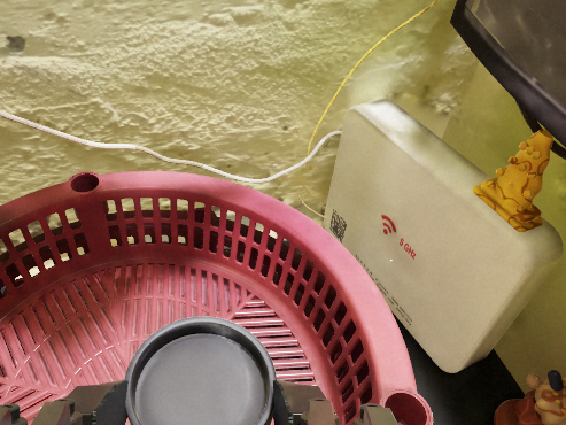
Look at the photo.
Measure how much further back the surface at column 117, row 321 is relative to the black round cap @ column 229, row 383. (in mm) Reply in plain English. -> The extra depth of the surface at column 117, row 321 over the black round cap @ column 229, row 383 is 153 millimeters.
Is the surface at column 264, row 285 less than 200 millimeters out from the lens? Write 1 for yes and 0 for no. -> 0
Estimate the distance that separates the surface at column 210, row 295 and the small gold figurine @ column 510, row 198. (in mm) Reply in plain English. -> The surface at column 210, row 295 and the small gold figurine @ column 510, row 198 sit about 217 millimeters from each other.
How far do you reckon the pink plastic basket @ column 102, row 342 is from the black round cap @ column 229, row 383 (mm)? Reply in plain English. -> The distance separating the pink plastic basket @ column 102, row 342 and the black round cap @ column 229, row 383 is roughly 175 millimeters.
